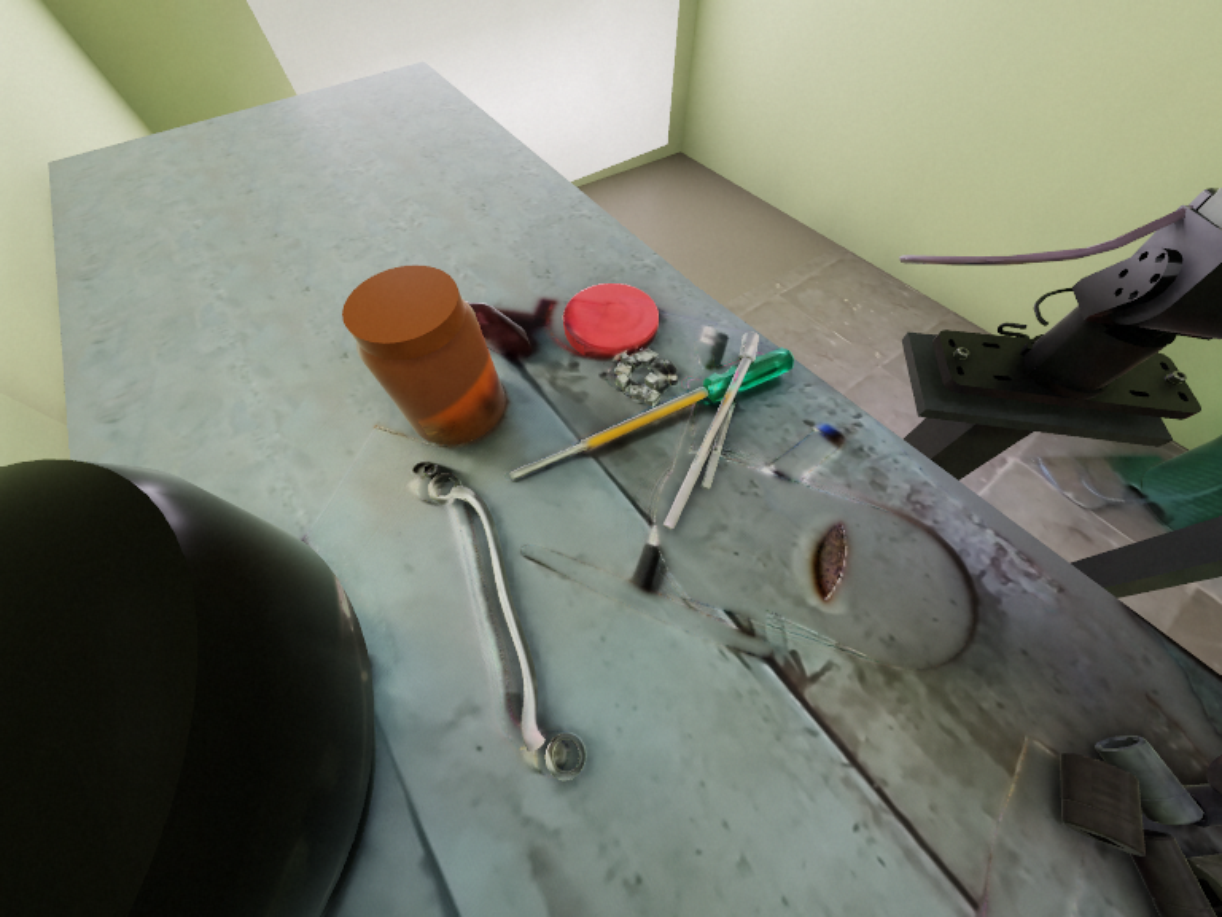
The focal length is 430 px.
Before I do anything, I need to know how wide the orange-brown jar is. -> approximately 8.9 centimetres
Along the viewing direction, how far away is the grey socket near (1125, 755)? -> approximately 26.0 centimetres
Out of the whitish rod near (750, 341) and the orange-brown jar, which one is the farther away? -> the whitish rod
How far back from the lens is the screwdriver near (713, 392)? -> approximately 41.0 centimetres
